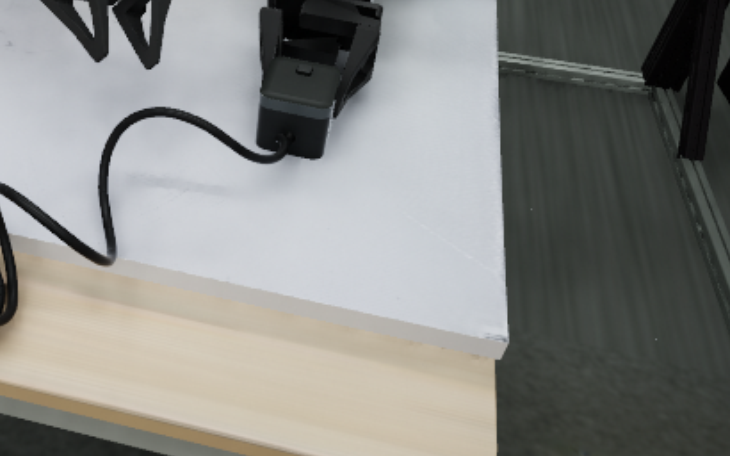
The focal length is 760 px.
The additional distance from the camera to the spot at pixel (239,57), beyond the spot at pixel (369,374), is 7 inches.
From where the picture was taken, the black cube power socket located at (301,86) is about 24 inches away.
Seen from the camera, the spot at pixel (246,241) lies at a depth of 22 inches.
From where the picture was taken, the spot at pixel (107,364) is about 20 inches away.
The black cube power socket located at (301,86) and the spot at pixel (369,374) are 9 inches apart.
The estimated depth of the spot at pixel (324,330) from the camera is 22 inches.
